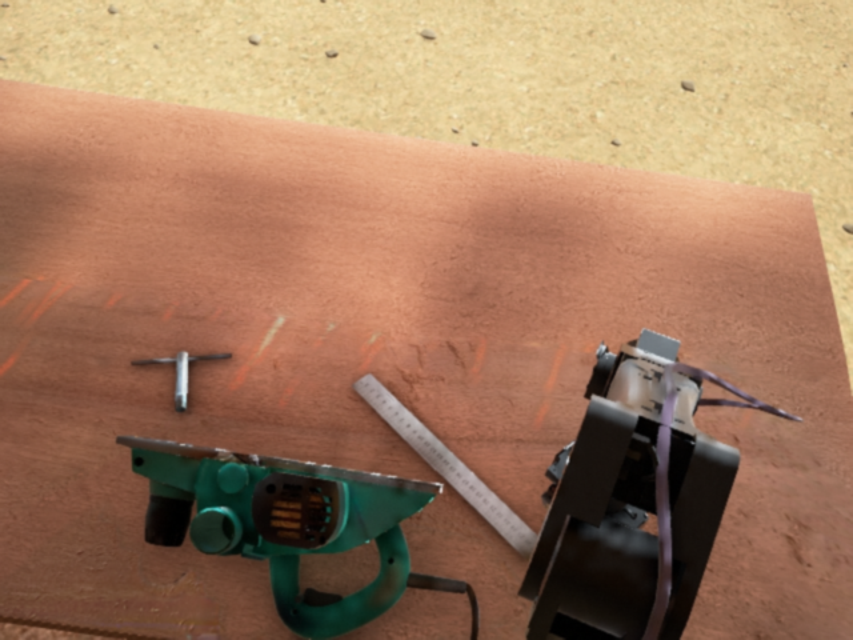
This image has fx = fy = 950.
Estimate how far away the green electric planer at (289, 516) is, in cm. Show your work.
Actual span ≈ 13.8 cm
Edges: (275, 608), (299, 461)
Apparent span = √((299 − 275)² + (608 − 461)²) = 149 px
Depth = focal length × actual span / apparent span = 950 × 13.8 / 149 = 88.0 cm
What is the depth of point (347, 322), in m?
1.115
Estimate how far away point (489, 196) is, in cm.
125.2
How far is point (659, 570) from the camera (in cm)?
51.8
